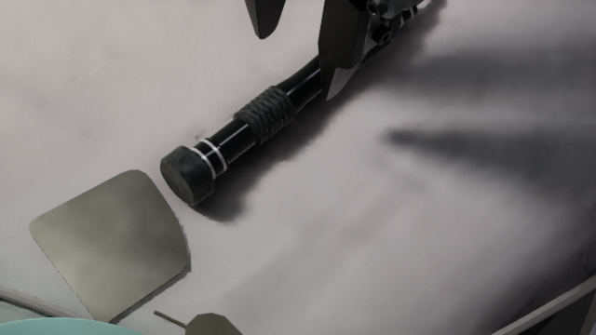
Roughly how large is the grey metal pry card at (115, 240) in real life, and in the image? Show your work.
Real span ≈ 3.9 cm
Edge pixels: (62, 276), (169, 204)
Span in pixels = √((169 − 62)² + (276 − 204)²) = 129 px
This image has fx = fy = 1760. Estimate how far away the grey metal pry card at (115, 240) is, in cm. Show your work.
Distance = focal length × real span ÷ span in pixels = 1760 × 3.9 ÷ 129 = 53.2 cm
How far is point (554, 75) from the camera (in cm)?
55.5
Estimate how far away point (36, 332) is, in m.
0.486
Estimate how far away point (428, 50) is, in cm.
55.9
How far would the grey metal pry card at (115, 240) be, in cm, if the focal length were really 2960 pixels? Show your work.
Distance = focal length × real span ÷ span in pixels = 2960 × 3.9 ÷ 129 = 89.5 cm
